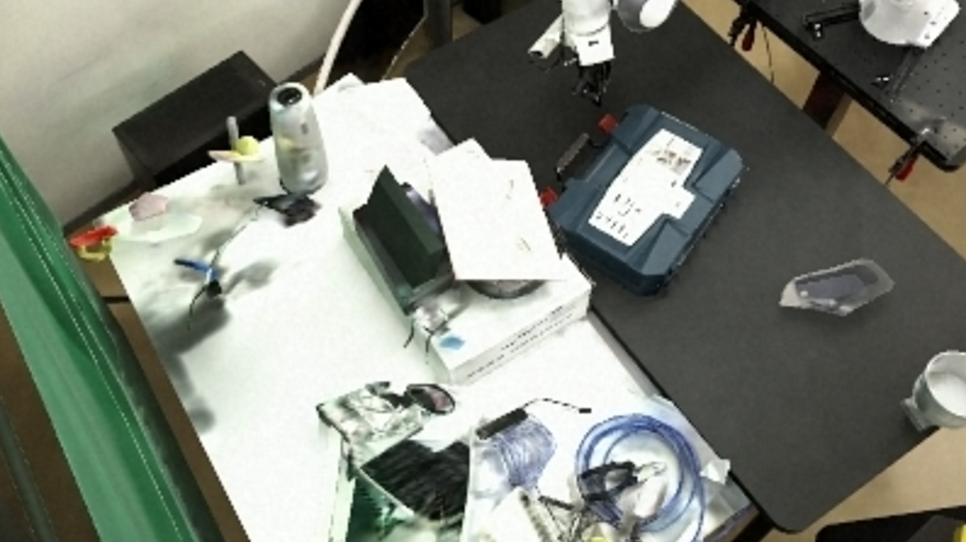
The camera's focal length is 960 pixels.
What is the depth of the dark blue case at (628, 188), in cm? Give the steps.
Physical size ~ 32.8 cm
Endpoints: (567, 152), (702, 233)
Size in pixels = sqrt((702 - 567)**2 + (233 - 152)**2) = 157 px
Depth = focal length * physical size / size in pixels = 960 * 32.8 / 157 = 200.6 cm
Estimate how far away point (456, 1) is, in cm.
335.9
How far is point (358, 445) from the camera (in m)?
1.718
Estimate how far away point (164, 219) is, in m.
2.047
